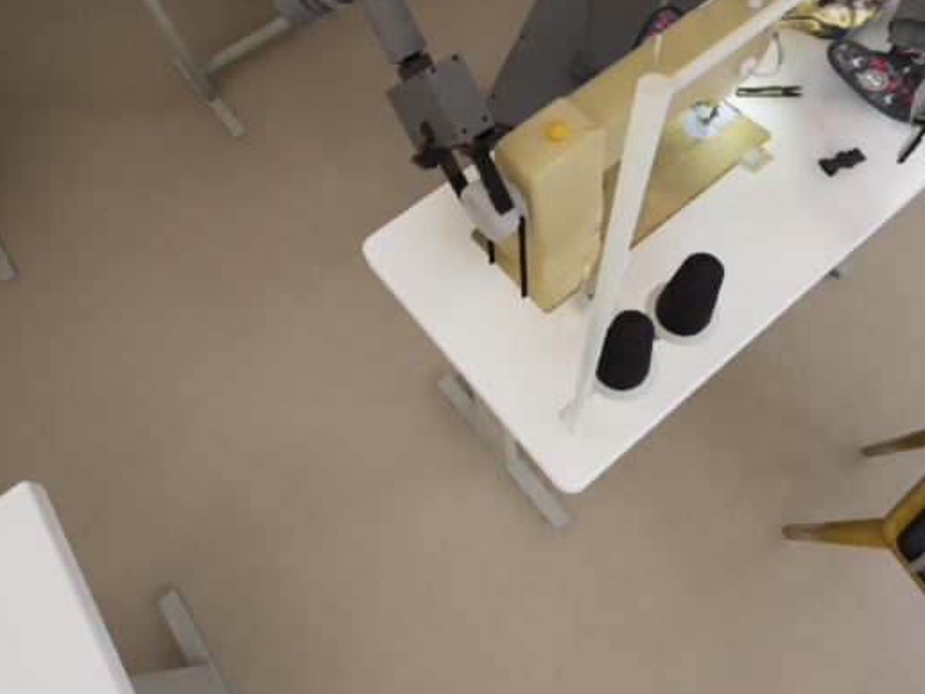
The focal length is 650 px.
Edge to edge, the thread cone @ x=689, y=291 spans 5.7 cm.
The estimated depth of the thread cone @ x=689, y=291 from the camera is 67.0 cm.
